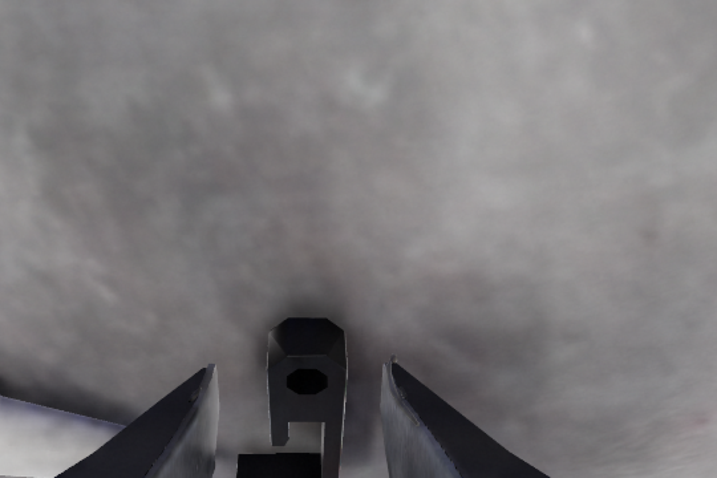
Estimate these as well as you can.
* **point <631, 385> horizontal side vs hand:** Right
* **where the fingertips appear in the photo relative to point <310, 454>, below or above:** Above
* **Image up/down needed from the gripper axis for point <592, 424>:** Down
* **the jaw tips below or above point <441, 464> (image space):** Above
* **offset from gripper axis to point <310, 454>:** 0.3cm right and 3.2cm down
